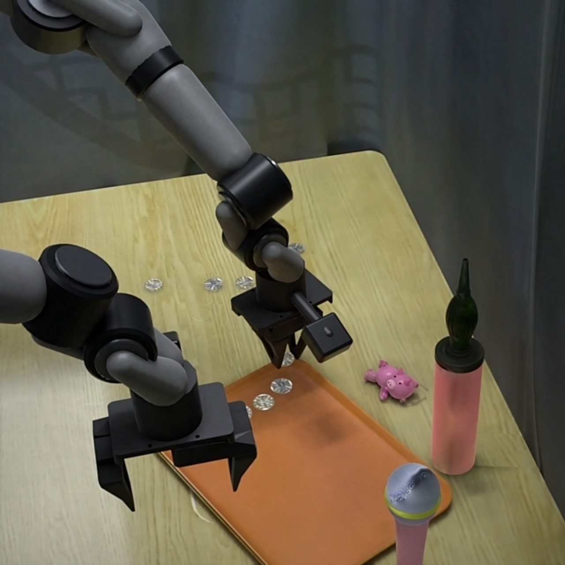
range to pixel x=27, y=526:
1.27 metres
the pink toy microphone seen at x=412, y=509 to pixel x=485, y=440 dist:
0.30 metres
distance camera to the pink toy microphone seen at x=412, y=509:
1.07 metres
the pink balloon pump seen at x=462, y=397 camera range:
1.23 metres
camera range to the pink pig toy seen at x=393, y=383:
1.39 metres
